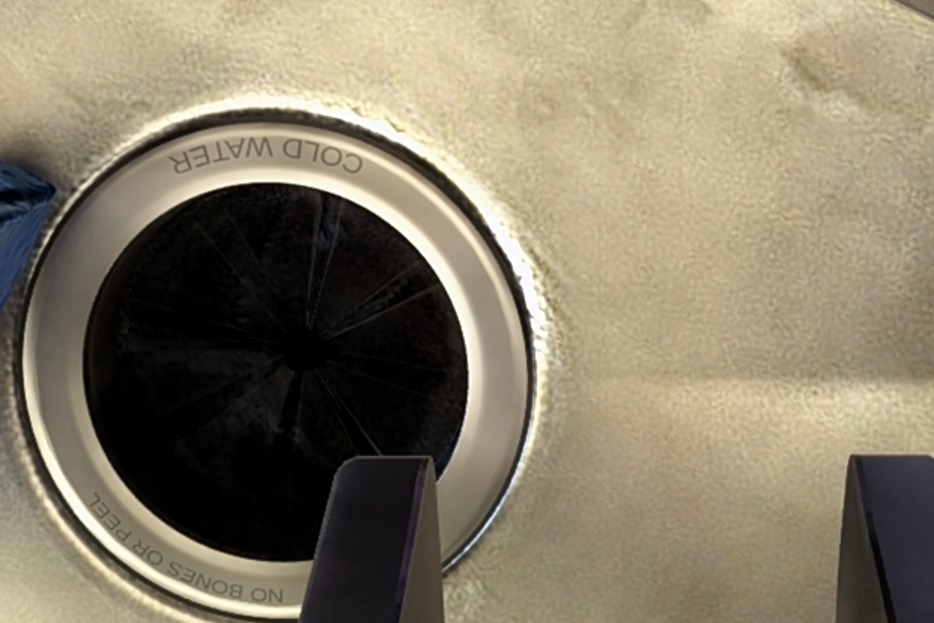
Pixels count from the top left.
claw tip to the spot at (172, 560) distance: 297 mm
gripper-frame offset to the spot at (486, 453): 34 mm to the left, 152 mm down, 221 mm forward
